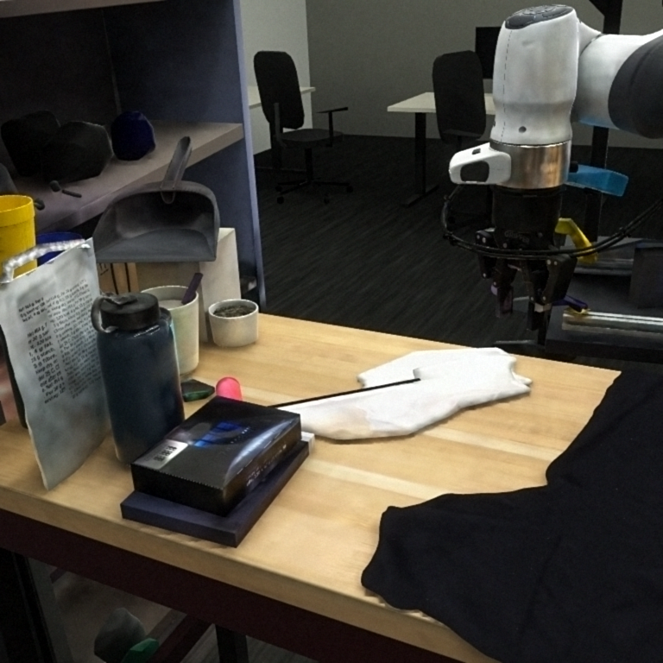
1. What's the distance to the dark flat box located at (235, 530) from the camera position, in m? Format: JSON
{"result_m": 0.836}
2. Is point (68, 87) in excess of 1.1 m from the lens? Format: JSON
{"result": true}
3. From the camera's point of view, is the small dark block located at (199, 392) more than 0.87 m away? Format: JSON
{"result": true}
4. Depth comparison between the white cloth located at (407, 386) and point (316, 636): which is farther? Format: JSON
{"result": "white cloth located at (407, 386)"}
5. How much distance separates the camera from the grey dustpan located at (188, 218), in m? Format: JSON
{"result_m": 1.425}
